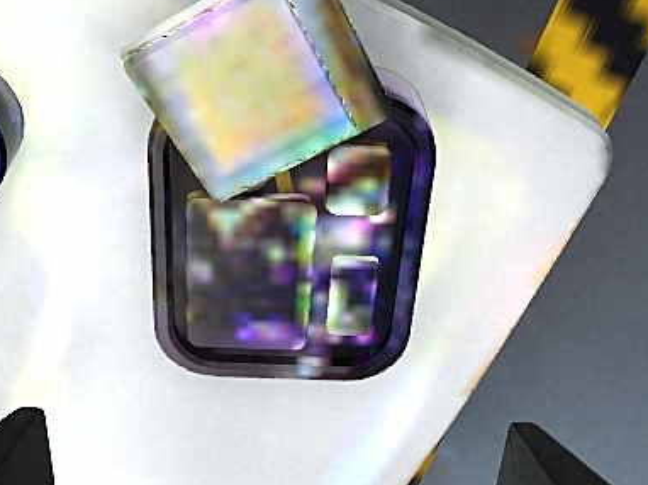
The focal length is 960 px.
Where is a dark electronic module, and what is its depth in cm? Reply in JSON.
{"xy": [289, 190], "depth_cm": 13.8}
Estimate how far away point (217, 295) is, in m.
0.147
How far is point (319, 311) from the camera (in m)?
0.151
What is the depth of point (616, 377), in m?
1.126
